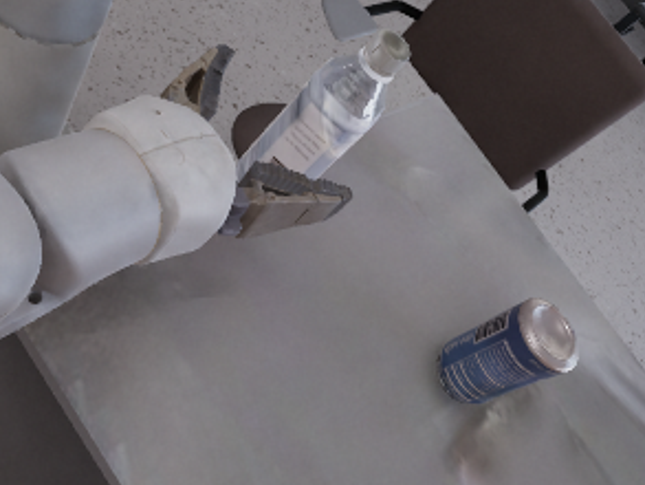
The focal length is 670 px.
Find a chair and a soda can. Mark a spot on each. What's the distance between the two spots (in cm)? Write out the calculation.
Chair: pixel (507, 29), depth ≈ 128.0 cm
Soda can: pixel (540, 340), depth ≈ 54.8 cm
Difference in the image plane ≈ 51.0 cm
Depth difference = 128.0 - 54.8 = 73.2 cm
Total distance = √(difference in the image plane² + depth difference²) = √(51.0² + 73.2²) = 89.2 cm
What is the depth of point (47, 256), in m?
0.322
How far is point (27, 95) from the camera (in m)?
0.871
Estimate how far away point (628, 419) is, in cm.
75.6
